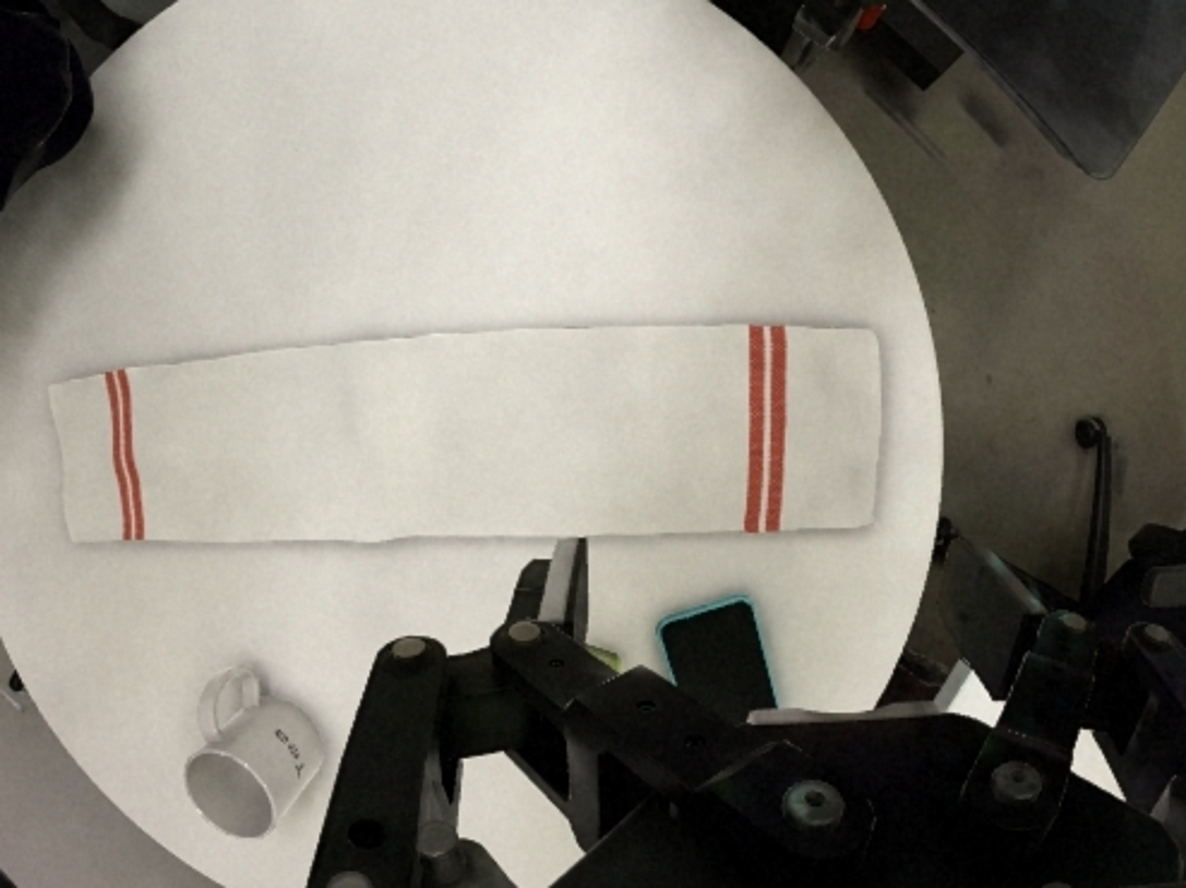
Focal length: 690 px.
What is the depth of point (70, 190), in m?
0.44
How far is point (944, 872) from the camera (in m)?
0.07
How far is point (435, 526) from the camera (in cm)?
47.4
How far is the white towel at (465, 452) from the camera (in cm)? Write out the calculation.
Actual span ≈ 14.1 cm
Endpoints: (463, 331), (468, 537)
Span in the image = sqrt((468 - 463)^2 + (537 - 331)^2) = 206 px
Distance from the camera = focal length * actual span / span in the image = 690 * 14.1 / 206 = 47.2 cm
